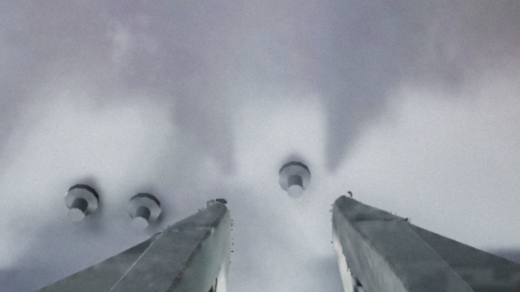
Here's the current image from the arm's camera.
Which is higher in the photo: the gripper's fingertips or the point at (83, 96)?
In the photo, the point at (83, 96) appears higher than the gripper's fingertips.
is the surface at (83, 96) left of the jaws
Yep.
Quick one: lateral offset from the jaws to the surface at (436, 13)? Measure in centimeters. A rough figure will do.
My estimate is 4 cm right.
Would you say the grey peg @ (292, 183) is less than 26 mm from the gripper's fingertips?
Yep.
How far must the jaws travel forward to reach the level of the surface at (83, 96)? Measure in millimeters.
22 mm.
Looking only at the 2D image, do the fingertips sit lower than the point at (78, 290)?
Nope.
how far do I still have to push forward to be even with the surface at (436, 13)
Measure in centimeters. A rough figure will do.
Estimated 2 cm.
